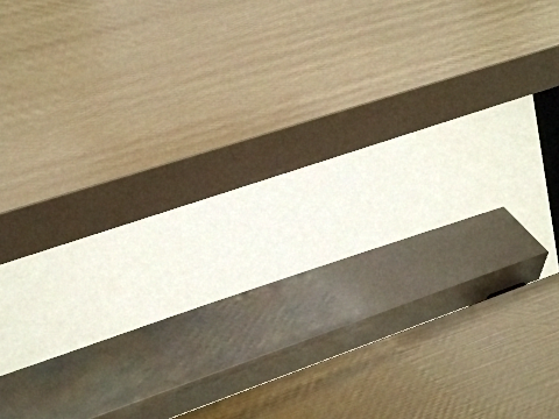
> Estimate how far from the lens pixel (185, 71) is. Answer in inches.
about 7.0 in
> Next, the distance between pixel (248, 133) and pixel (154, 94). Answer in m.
about 0.027 m
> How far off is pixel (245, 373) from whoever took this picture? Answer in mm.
about 281 mm
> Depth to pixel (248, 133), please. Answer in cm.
about 16.1 cm
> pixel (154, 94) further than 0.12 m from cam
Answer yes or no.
yes
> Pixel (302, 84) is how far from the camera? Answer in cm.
about 17.4 cm
